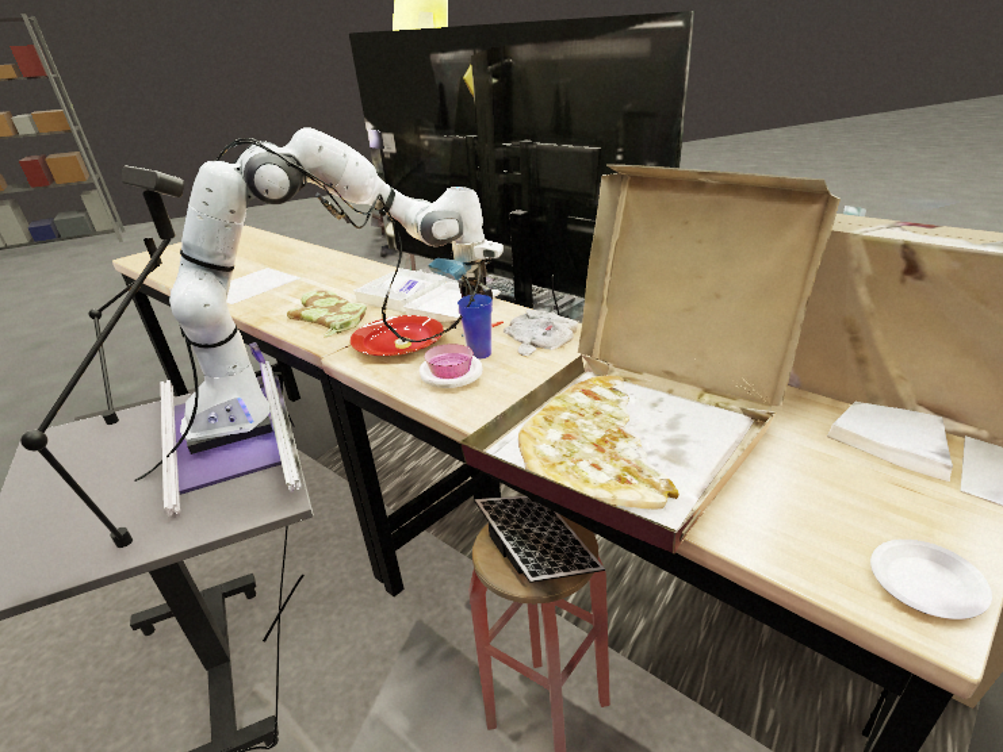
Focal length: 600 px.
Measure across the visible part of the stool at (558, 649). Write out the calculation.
Real size ~ 35.9 cm
Opposite edges: (476, 652), (607, 648)
Size in the image = sqrt((607 - 476)**2 + (652 - 648)**2) = 131 px
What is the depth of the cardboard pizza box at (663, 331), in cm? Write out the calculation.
Real size ~ 50.9 cm
Opposite edges: (586, 290), (784, 395)
Size in the image = sqrt((784 - 586)**2 + (395 - 290)**2) = 224 px
Depth = focal length * real size / size in the image = 600 * 50.9 / 224 = 136.3 cm
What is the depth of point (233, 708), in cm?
171.6
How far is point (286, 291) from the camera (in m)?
2.063
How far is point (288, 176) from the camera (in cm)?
124.3
